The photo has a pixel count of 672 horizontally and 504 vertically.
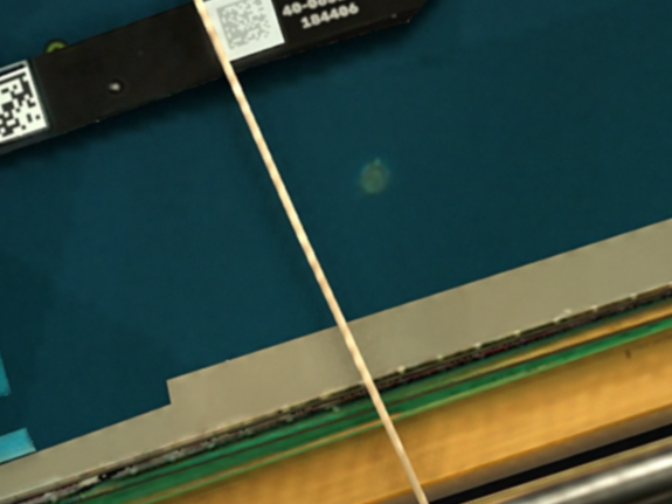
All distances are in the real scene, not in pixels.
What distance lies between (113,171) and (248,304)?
0.080ft

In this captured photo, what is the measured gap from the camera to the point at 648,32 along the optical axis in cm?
45.2

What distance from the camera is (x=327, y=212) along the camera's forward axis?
1.471ft

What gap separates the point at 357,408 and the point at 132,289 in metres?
0.031

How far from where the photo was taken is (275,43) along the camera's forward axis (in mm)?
451

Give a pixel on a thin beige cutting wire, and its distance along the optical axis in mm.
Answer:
[235,85], 448 mm

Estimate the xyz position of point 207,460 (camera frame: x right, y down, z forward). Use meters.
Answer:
(-0.016, 0.025, 0.444)

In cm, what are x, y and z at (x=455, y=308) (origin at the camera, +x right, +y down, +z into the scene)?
(1.5, 0.7, 44.5)

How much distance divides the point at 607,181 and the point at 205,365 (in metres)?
0.055

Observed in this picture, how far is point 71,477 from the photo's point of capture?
442 millimetres

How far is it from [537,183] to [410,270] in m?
0.019

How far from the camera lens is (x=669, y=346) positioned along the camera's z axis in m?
0.449

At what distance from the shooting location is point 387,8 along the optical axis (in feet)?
1.484

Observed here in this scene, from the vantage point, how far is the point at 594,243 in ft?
1.462

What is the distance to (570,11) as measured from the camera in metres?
0.453
